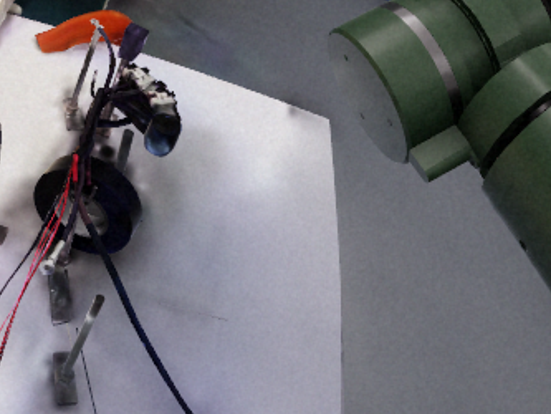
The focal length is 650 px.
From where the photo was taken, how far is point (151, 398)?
42.4 cm

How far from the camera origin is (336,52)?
0.360m

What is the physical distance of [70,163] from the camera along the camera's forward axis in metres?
0.426

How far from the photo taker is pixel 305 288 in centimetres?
55.3

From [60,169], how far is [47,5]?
333mm

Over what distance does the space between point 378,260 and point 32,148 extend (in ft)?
4.873

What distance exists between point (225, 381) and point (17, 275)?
169 millimetres

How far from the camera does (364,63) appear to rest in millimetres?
327

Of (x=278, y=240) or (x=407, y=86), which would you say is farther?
(x=278, y=240)

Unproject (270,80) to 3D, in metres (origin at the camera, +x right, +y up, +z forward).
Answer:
(-0.012, 0.441, 2.256)

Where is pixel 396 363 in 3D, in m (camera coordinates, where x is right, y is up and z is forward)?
(0.325, -0.406, 1.675)

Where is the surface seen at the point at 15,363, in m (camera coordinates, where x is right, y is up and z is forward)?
(-0.168, -0.102, 0.393)

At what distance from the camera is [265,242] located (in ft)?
1.859

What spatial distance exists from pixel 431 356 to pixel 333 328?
51.49 inches

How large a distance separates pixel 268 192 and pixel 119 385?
25.2 centimetres

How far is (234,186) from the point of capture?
0.595 m

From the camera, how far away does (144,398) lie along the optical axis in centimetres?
42.1

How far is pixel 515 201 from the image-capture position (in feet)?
1.003

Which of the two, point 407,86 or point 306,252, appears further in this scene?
point 306,252

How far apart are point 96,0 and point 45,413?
0.502 m
